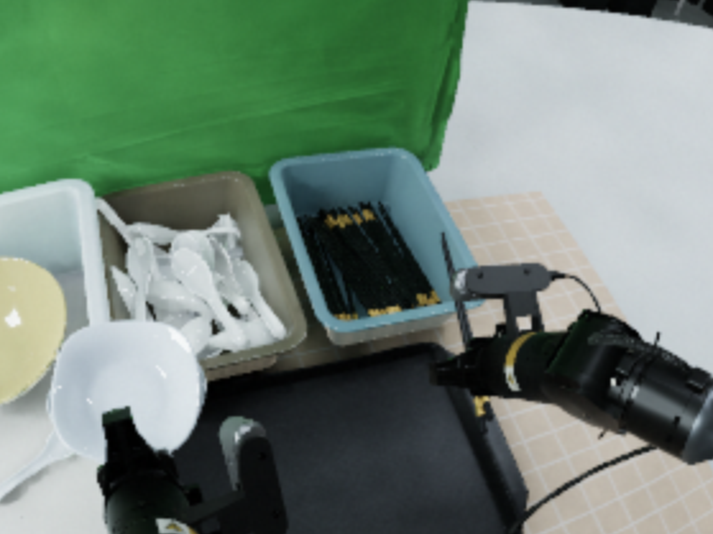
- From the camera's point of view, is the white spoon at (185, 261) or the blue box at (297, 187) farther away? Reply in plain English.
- Measured from the camera, the farther of the blue box at (297, 187) and the white spoon at (185, 261) is the blue box.
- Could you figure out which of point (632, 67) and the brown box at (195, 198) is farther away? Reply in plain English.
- Comparing how far point (632, 67) and the brown box at (195, 198) are from the camera, the farther is point (632, 67).
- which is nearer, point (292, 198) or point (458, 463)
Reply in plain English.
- Of point (292, 198) and point (458, 463), the one in front from the camera's view is point (458, 463).
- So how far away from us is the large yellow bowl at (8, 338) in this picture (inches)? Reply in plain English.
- The large yellow bowl at (8, 338) lies at roughly 26.3 in from the camera.
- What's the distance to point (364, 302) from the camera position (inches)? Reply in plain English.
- From the lens, point (364, 302) is about 31.2 in away.
